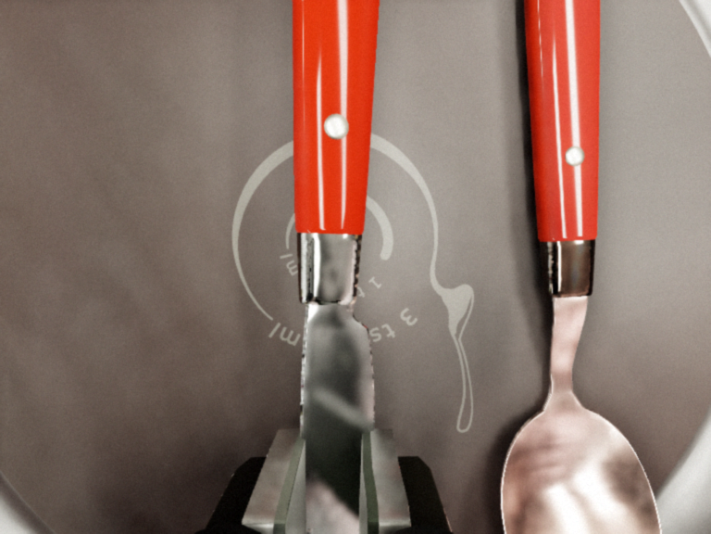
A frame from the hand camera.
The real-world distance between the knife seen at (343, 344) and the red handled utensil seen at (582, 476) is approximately 84 millimeters.
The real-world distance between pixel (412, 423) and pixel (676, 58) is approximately 121 millimeters.
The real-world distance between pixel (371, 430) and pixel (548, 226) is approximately 66 millimeters.
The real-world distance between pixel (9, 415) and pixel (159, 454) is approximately 43 millimeters.
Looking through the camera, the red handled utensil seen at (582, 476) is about 130 millimeters away.
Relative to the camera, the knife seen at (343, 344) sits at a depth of 99 millimeters.
